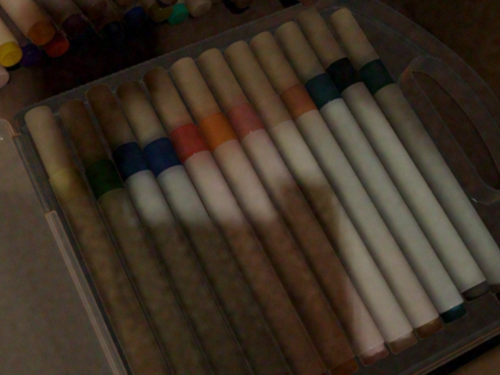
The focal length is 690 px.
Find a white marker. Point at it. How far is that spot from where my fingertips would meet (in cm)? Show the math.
Where the fingertips would meet: pixel (203, 246), depth ≈ 9.5 cm
White marker: pixel (281, 307), depth ≈ 22.6 cm
Forward = object depth − fingertip depth = 22.6 − 9.5 = 13.1 cm
Right of the fingertips ≈ 2.3 cm
Down from the fingertips ≈ 3.5 cm
Total distance = √(forward² + right² + down²) = √(13.1² + 2.3² + 3.5²) = 13.8 cm
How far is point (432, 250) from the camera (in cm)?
24.1
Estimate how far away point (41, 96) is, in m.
0.26
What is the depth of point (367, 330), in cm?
22.6
